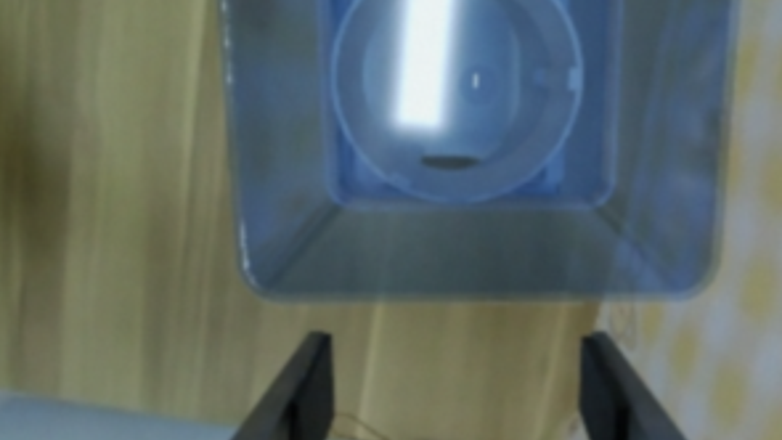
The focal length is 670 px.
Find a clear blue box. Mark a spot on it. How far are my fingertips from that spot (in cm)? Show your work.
Where the fingertips would meet: pixel (457, 373), depth ≈ 18.7 cm
Clear blue box: pixel (528, 160), depth ≈ 14.2 cm
Forward = object depth − fingertip depth = 14.2 − 18.7 = -4.5 cm
Right of the fingertips ≈ 1.5 cm
Down from the fingertips ≈ -5.6 cm
Distance = √(forward² + right² + down²) = √((-4.5)² + 1.5² + (-5.6)²) = 7.3 cm
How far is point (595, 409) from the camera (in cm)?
16.6
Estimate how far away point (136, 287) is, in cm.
47.1
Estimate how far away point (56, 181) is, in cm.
45.6
